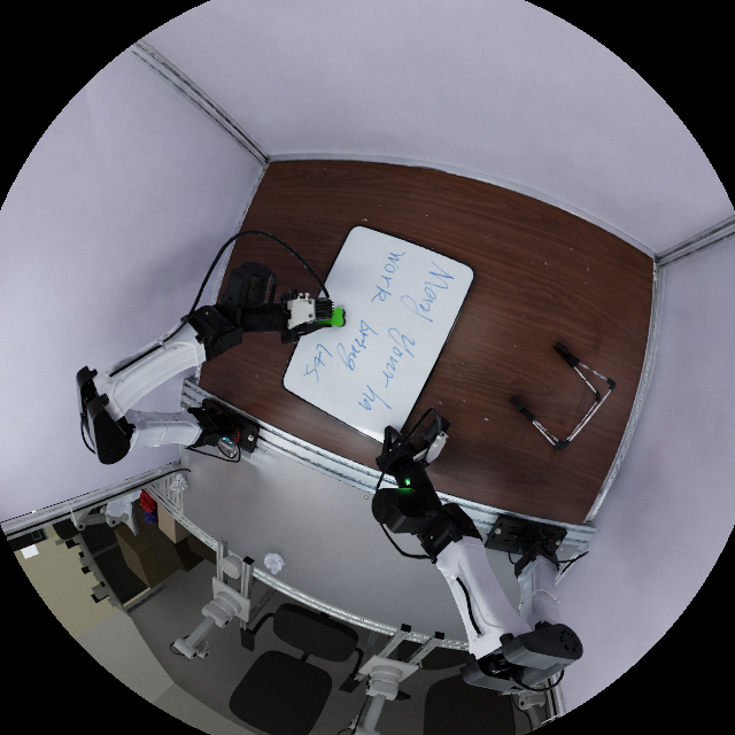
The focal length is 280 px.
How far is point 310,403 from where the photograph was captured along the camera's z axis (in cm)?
59.9

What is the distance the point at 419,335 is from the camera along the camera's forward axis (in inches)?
21.28

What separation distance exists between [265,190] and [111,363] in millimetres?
611

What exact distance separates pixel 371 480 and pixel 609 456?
57.1 cm

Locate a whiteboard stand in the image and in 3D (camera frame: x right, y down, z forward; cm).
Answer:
(515, 402), at (28.6, 6.8, 47.8)

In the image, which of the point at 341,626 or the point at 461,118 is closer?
the point at 461,118

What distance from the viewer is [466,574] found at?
0.871 ft

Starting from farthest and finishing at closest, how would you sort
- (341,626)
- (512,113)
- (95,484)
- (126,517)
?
(341,626)
(126,517)
(95,484)
(512,113)

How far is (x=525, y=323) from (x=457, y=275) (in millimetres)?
171

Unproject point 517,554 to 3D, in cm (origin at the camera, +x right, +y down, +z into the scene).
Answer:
(35.8, 44.5, 48.3)

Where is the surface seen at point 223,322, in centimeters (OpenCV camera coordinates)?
(-22.7, -7.1, 38.9)

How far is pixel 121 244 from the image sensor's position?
386mm

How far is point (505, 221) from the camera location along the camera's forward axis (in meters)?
0.491

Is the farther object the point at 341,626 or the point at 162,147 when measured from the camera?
the point at 341,626

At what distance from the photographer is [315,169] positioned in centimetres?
59.2

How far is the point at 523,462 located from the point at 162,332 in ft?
3.054

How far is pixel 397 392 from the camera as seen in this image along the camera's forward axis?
1.818ft

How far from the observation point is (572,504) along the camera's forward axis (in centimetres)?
46.4
